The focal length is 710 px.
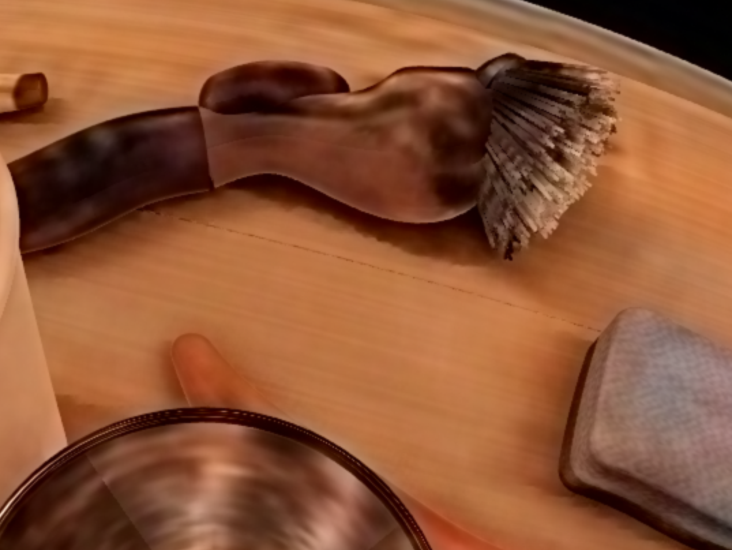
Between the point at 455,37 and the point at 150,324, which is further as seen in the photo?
the point at 455,37

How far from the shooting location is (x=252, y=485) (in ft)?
0.370

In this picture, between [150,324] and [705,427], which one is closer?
[705,427]

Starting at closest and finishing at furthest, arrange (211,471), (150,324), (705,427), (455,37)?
(211,471)
(705,427)
(150,324)
(455,37)

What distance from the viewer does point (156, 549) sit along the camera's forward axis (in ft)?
0.422

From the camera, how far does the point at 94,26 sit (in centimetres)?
29.4

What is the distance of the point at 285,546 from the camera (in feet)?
0.422

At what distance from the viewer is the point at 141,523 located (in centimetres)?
11.7

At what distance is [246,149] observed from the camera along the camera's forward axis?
23.0cm

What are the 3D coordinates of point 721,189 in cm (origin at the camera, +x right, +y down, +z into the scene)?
(16.1, -4.1, 29.1)

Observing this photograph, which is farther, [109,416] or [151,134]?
[151,134]

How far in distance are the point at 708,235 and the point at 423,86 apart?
5.58 inches

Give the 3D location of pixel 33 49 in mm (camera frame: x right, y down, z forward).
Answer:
(-145, -106, 282)

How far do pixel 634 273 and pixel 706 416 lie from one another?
7.2 cm

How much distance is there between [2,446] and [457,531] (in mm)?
114

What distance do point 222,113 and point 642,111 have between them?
19.5 centimetres

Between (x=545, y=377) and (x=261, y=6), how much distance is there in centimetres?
20.9

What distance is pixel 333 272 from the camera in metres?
0.236

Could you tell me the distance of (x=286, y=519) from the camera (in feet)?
0.391

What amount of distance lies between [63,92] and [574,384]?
0.227 m

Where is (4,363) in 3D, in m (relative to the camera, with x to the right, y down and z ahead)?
(-0.059, 0.014, 0.105)

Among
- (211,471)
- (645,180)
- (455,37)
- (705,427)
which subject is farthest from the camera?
(455,37)

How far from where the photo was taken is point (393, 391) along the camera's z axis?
0.215 meters
